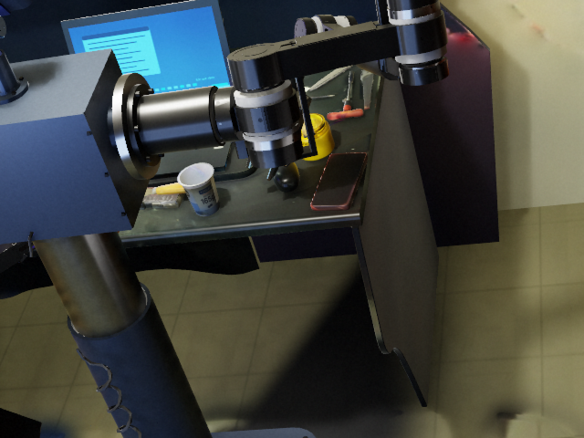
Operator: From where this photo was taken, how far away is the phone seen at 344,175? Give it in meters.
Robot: roughly 2.46 metres
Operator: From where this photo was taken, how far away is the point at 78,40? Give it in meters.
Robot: roughly 2.73 metres
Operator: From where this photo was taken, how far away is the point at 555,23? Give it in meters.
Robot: roughly 3.03 metres
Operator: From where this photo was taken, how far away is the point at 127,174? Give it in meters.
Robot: roughly 1.93 metres
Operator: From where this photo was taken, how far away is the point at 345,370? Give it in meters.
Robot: roughly 3.11 metres
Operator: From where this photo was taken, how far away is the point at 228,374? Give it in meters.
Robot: roughly 3.20 metres
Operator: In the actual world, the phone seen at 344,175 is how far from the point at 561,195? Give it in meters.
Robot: roughly 1.12 metres
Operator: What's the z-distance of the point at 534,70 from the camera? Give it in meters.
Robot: roughly 3.13 metres
